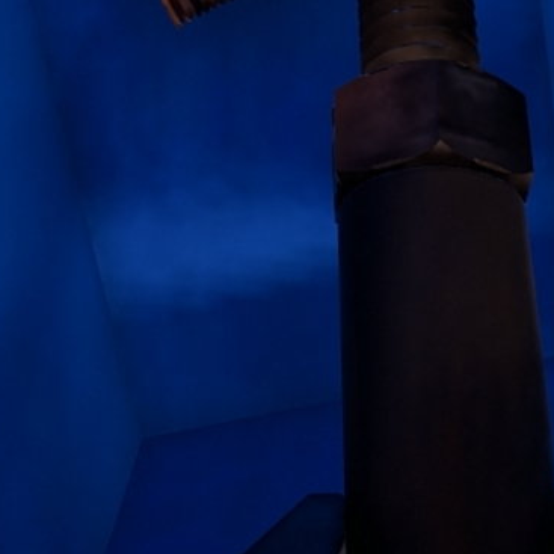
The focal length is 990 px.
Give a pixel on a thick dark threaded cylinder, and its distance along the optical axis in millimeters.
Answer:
(415, 251), 104 millimeters

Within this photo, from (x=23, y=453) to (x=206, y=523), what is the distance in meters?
0.046

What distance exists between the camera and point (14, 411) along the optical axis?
5.92 inches

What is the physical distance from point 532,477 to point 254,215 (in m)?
0.126

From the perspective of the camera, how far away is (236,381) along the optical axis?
224 millimetres

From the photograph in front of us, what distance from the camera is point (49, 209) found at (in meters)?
0.188

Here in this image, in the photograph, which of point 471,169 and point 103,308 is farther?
point 103,308

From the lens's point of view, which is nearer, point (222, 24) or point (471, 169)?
point (471, 169)

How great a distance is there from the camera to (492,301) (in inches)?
4.00

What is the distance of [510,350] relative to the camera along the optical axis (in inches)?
3.95

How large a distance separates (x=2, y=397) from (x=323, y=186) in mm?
90

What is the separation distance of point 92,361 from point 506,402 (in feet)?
0.385

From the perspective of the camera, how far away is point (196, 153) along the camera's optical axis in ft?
0.691

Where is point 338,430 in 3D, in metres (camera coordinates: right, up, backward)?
(0.013, -0.032, -0.210)

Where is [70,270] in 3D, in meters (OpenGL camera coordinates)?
(-0.040, 0.001, -0.195)

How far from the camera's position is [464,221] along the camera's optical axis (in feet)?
0.343

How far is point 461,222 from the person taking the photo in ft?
0.343
